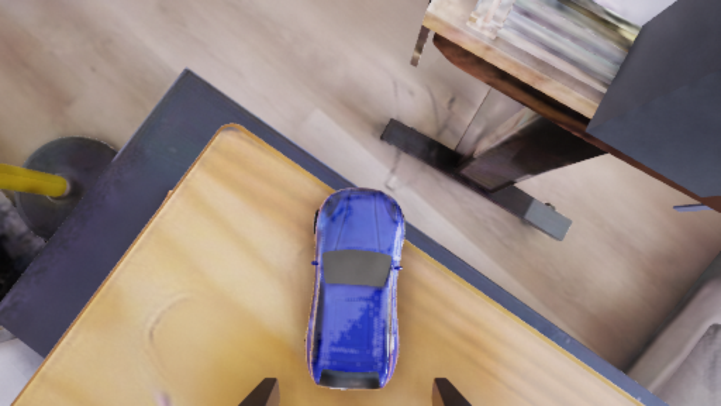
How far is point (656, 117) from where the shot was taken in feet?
0.973

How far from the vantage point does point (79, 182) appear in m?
1.014

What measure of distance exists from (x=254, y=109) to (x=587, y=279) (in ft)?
3.888

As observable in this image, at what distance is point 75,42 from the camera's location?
1120 mm

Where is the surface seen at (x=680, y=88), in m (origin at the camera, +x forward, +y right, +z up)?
(0.258, 0.244, 0.087)

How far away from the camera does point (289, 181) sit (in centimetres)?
13.5

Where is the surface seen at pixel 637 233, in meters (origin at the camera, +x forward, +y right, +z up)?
(1.073, 0.873, -0.096)

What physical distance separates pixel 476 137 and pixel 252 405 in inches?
40.27

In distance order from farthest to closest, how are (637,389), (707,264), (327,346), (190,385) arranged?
1. (707,264)
2. (637,389)
3. (190,385)
4. (327,346)

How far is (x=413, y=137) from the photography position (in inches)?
39.71

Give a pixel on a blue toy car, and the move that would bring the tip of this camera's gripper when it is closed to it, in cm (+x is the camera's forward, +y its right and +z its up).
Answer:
[368,300], offset (-0.1, 0.4, 2.7)

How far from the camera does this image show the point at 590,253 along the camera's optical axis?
3.497ft

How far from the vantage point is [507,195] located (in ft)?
3.264

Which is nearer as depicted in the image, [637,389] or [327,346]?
[327,346]

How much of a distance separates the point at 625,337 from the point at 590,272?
0.218 metres

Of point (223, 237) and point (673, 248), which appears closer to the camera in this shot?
point (223, 237)

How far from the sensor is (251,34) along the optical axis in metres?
1.128

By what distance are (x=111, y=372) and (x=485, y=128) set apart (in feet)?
3.411
